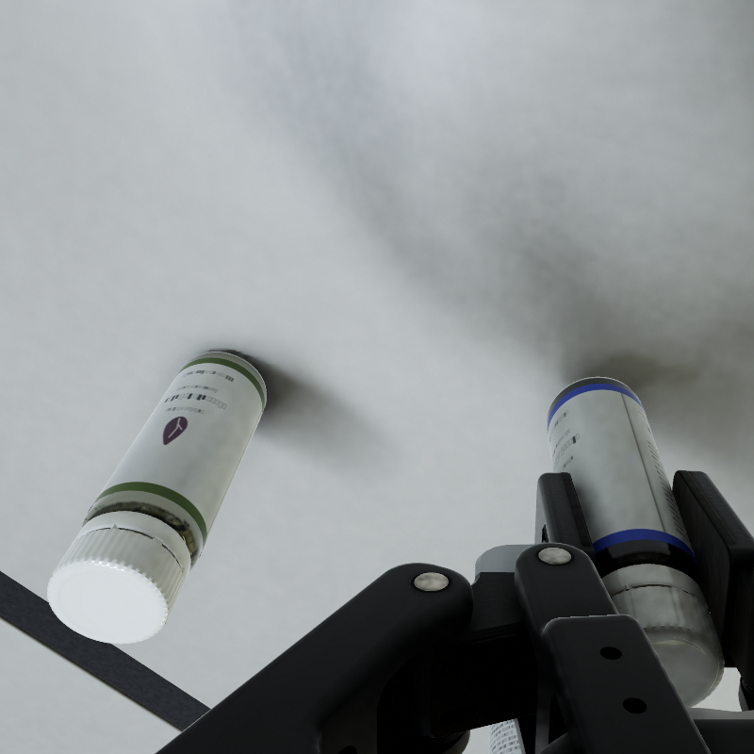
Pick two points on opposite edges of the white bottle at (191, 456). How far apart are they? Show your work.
Actual size: about 2.3 cm
Endpoints: (138, 433), (235, 475)
Size in the image = sqrt((235 - 138)^2 + (475 - 433)^2) = 106 px
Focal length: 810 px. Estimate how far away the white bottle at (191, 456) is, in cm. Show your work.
Depth = focal length * actual size / size in the image = 810 * 2.3 / 106 = 17.6 cm
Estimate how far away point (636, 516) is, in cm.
14.8
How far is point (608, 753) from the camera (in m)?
0.08
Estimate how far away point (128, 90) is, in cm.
18.1
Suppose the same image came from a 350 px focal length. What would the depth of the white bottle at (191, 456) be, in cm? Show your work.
Depth = focal length * actual size / size in the image = 350 * 2.3 / 106 = 7.6 cm
